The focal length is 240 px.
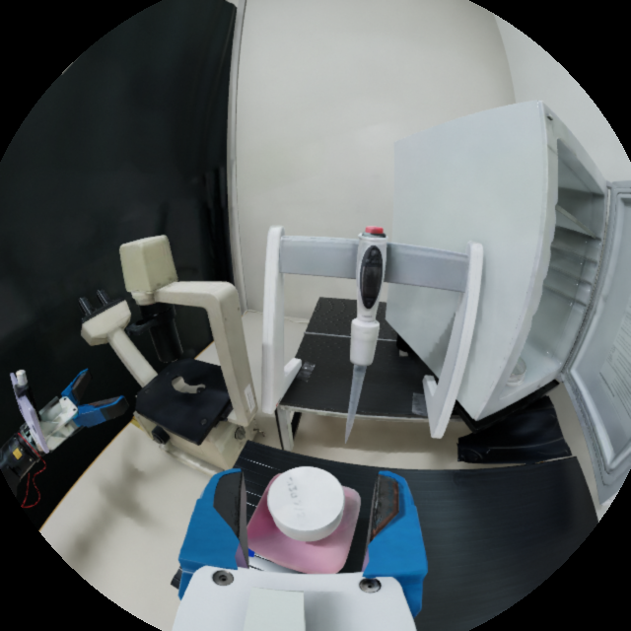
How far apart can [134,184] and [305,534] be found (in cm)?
81.6

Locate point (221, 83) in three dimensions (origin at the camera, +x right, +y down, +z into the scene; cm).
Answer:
(-38.7, -95.6, 61.1)

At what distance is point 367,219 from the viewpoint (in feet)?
2.676

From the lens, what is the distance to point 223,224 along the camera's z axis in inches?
35.56

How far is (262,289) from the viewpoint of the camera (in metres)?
1.068

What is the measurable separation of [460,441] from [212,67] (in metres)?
1.360

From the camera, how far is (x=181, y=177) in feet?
2.136

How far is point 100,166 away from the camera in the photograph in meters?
0.365

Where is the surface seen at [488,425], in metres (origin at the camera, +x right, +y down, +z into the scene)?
(0.273, 0.173, 0.285)

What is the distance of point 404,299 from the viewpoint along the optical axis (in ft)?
1.606

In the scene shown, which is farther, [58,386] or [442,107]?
[442,107]

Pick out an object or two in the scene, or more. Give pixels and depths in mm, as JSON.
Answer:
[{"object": "beige microscope", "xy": [184, 404], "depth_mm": 353}, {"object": "pink bottle", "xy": [306, 506], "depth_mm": 91}]

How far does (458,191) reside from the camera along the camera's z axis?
0.934 ft

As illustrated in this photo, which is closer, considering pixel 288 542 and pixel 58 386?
pixel 288 542

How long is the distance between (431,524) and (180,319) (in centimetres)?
90.9

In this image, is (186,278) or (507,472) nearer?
(507,472)

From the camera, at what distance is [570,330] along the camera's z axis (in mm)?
300

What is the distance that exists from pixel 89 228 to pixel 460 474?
0.920 m
